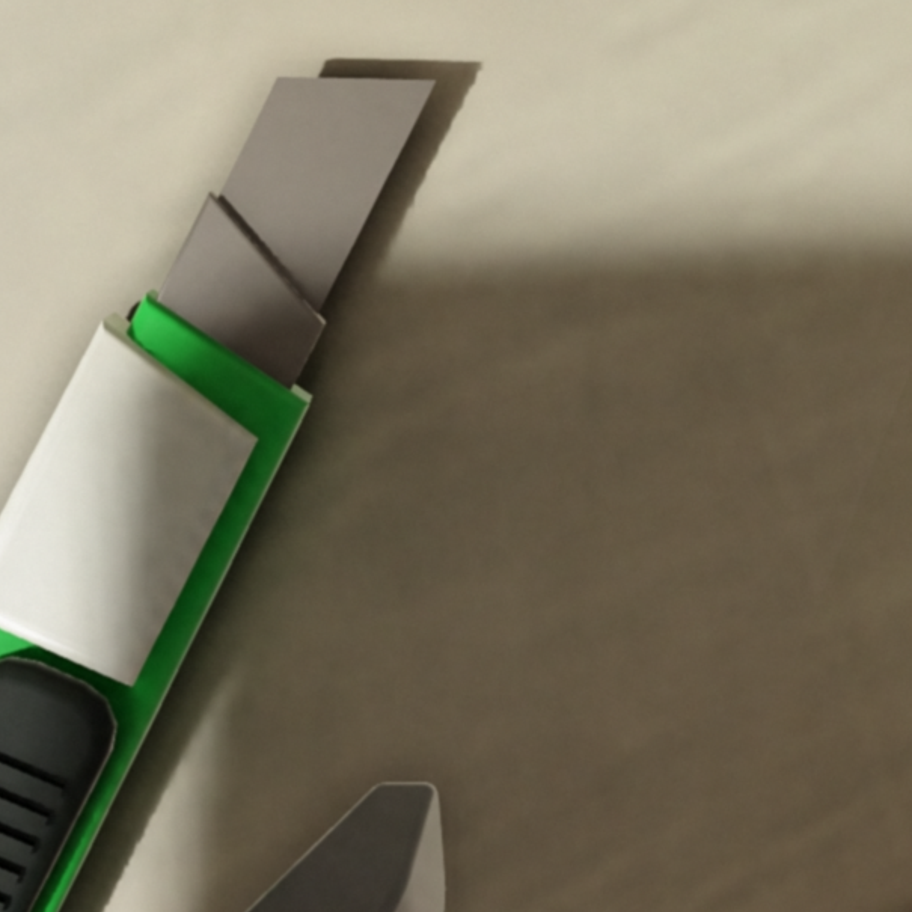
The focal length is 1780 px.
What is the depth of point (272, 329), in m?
0.137
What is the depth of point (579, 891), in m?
0.158
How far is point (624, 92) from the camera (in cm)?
14.4
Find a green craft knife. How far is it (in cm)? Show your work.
Position in the image: (52, 668)
Edges: (0, 517), (203, 617)
Apparent span = sqrt((203 - 0)^2 + (617 - 517)^2) = 226 px
Actual span ≈ 1.7 cm
Distance from the camera = focal length * actual span / apparent span = 1780 * 1.7 / 226 = 13.4 cm
